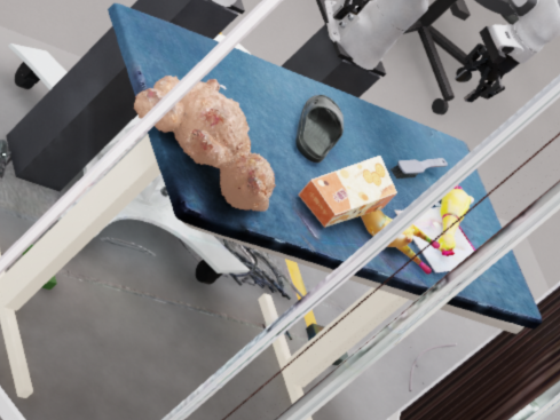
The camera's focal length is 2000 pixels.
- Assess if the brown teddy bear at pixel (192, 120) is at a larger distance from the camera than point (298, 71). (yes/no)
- no
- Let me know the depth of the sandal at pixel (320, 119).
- approx. 471 centimeters
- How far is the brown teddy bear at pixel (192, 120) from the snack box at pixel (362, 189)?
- approx. 50 centimeters
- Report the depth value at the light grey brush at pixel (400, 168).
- approx. 483 centimeters
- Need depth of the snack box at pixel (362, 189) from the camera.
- approx. 449 centimeters
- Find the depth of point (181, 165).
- approx. 419 centimeters
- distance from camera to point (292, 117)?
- approx. 466 centimeters
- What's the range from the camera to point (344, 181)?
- approx. 447 centimeters
